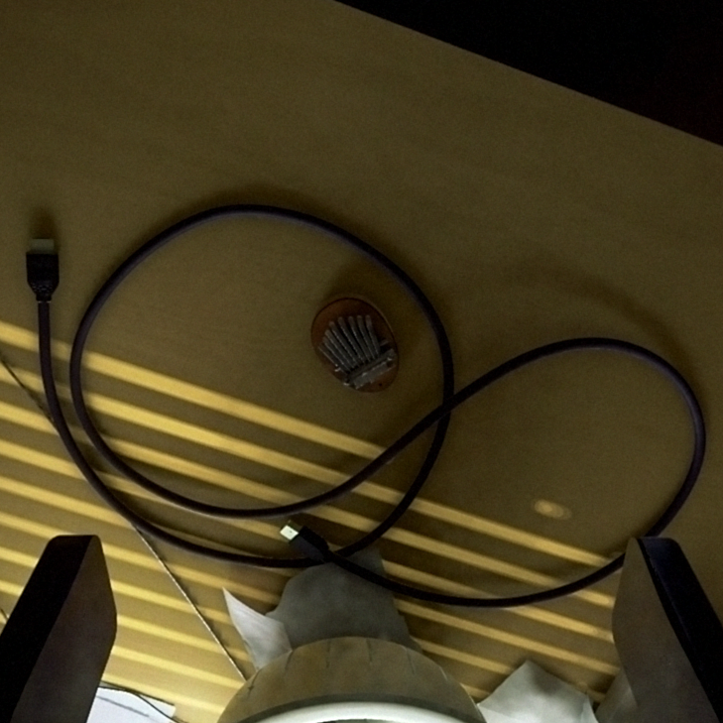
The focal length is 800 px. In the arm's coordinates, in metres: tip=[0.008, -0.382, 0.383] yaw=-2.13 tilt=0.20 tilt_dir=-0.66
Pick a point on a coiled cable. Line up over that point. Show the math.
Coiled cable: at (41, 273)
Spot straight below the gripper: (346, 240)
Offset right in the image ≈ -0.195 m
Offset up in the image ≈ -0.020 m
Image right, in the arm's axes = (cos(yaw), sin(yaw)) = (cos(-2.13), sin(-2.13)) = (-0.531, -0.848)
Image up, in the arm's axes = (-sin(yaw), cos(yaw)) = (0.848, -0.531)
Move = offset right × image right + offset up × image up = -0.195 × (-0.531, -0.848) + (-0.020) × (0.848, -0.531) = (0.087, 0.176) m
New position = tip + move = (0.008, -0.382) + (0.087, 0.176) = (0.095, -0.206) m
Length of the move = √(0.087² + 0.176²) = 0.196 m
Lined up already (within 0.02 m)? 0.196 ≥ 0.02, so no
